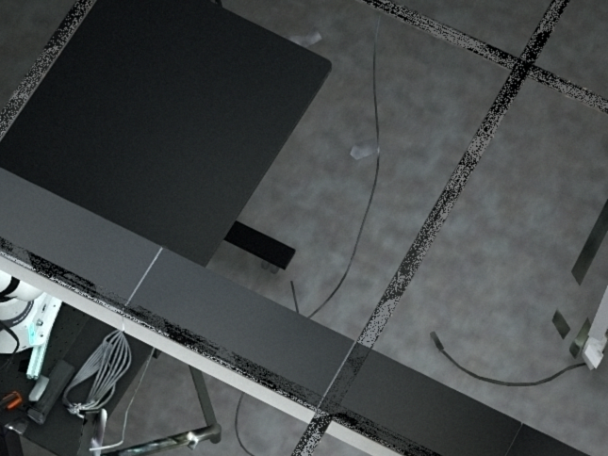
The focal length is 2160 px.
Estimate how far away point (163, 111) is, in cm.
516.0
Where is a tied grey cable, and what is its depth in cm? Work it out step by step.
Pixel: (94, 363)
Edges: (84, 363), (114, 385)
Span in the image = sqrt((114 - 84)^2 + (385 - 363)^2) = 37 px
Real span ≈ 8.8 cm
Distance from the camera = focal length * real span / span in the image = 2160 * 8.8 / 37 = 513.7 cm
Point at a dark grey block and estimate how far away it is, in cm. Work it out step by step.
Pixel: (57, 377)
Edges: (29, 419), (64, 360)
Span in the image = sqrt((64 - 29)^2 + (419 - 360)^2) = 69 px
Real span ≈ 15.5 cm
Distance from the camera = focal length * real span / span in the image = 2160 * 15.5 / 69 = 485.2 cm
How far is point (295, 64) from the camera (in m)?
5.225
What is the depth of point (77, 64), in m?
5.209
